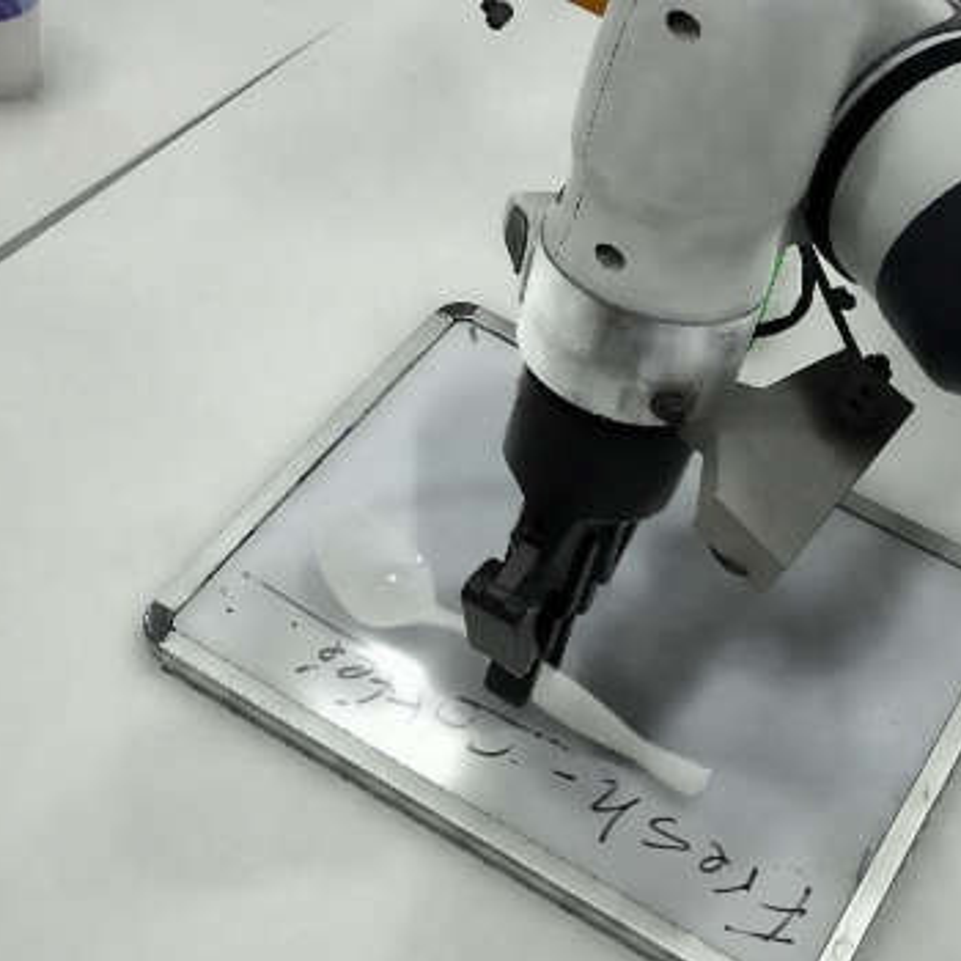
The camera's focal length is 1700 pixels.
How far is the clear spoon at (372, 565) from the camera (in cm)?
79.3
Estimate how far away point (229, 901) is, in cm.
72.7
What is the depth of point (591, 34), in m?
1.138
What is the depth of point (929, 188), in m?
0.559
